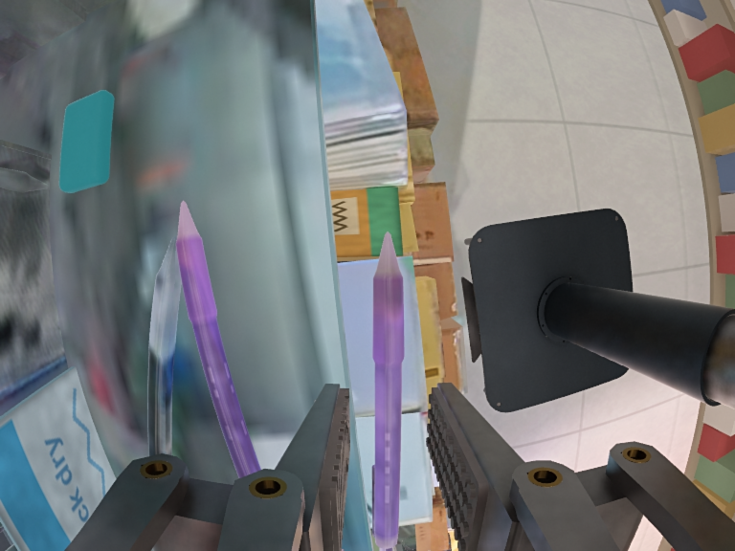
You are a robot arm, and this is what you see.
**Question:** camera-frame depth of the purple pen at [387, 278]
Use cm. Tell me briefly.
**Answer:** The purple pen at [387, 278] sits 12.0 cm from the camera.

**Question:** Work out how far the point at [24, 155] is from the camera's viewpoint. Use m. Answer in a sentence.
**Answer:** The z-distance from the camera to the point at [24, 155] is 0.106 m.

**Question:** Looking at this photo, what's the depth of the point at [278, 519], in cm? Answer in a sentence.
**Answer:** The estimated depth of the point at [278, 519] from the camera is 4.1 cm.

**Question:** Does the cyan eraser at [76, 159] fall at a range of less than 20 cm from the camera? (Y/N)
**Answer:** Y

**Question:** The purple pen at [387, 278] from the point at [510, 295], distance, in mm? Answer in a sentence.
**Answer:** Going straight from the purple pen at [387, 278] to the point at [510, 295] covers 878 mm.

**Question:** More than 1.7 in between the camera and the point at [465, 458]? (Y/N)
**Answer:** Y

